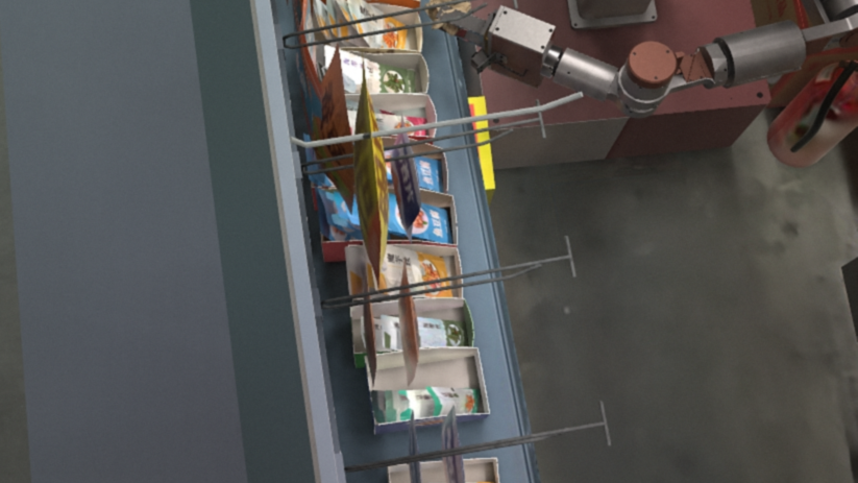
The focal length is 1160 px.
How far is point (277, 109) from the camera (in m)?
0.924
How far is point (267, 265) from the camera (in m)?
0.765
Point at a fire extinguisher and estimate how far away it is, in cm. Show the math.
Position in the image: (827, 125)
Opposite edges: (799, 92), (844, 137)
Size in pixels = sqrt((844 - 799)^2 + (137 - 92)^2) = 64 px
Physical size ≈ 13.1 cm
Depth = focal length * physical size / size in pixels = 1160 * 13.1 / 64 = 237.4 cm
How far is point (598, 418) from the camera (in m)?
2.483
